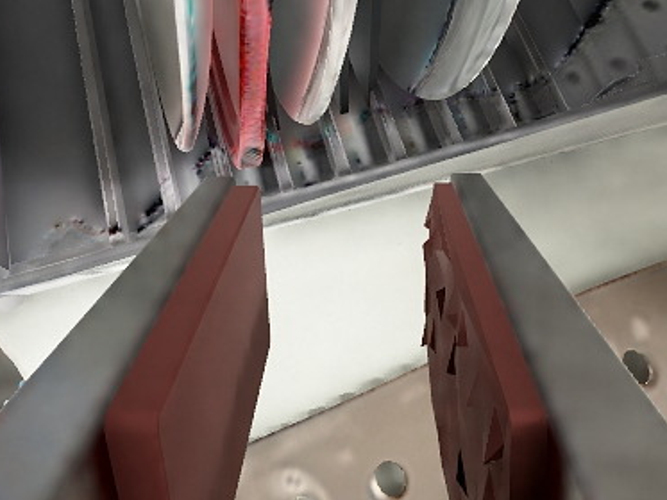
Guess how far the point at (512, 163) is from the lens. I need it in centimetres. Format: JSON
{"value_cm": 23.4}

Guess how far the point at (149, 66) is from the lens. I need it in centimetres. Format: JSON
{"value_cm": 23.5}

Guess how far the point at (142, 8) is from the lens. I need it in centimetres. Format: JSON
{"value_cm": 25.1}

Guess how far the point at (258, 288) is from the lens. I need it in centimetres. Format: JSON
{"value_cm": 7.3}

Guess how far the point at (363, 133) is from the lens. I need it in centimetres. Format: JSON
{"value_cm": 23.0}

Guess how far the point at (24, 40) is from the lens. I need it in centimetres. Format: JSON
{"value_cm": 25.3}

